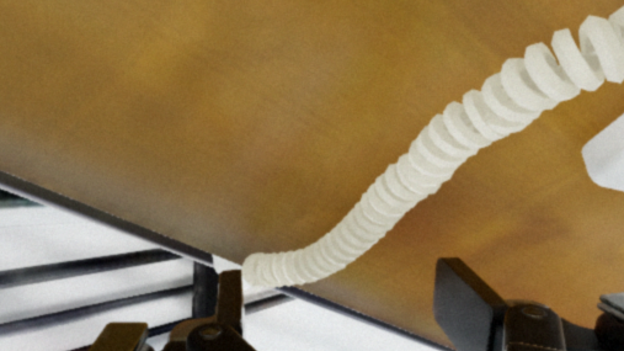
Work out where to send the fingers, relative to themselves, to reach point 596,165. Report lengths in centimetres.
Right by 8.9 cm, up by 3.7 cm and forward by 1.1 cm
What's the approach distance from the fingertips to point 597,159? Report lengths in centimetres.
1.2 cm
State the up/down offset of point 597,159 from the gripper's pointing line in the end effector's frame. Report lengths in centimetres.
Up by 3.8 cm
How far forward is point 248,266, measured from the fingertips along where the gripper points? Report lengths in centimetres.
3.5 cm
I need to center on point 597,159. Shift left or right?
Right
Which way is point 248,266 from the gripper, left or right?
Left
